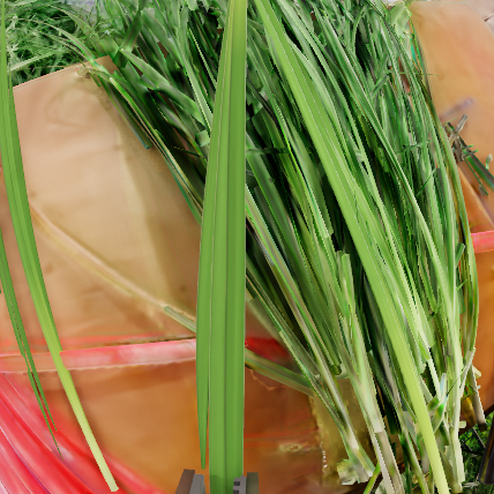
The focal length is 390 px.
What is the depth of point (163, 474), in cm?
20.8
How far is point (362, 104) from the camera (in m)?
0.23
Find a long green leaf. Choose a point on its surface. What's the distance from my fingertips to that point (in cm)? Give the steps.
Where the fingertips would meet: at (221, 486), depth ≈ 10.4 cm
Long green leaf: at (227, 372), depth ≈ 11.3 cm
Ahead = object depth - fingertip depth = 11.3 - 10.4 = 0.9 cm
Right of the fingertips ≈ 0.3 cm
Down from the fingertips ≈ -3.9 cm
Straight-line distance = sqrt(ahead^2 + right^2 + down^2) = sqrt(0.9^2 + 0.3^2 + (-3.9)^2) = 4.0 cm
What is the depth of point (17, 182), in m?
0.24
